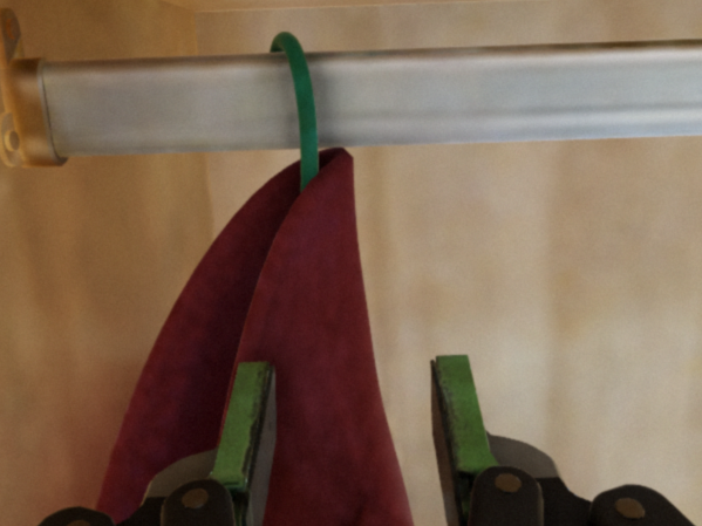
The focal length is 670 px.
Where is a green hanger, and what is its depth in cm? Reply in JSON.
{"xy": [302, 84], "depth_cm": 18.5}
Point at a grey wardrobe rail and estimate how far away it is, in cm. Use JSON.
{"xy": [354, 80], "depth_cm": 20.2}
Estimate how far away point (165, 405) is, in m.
0.214
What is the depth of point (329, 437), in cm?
17.6
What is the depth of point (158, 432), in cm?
21.5
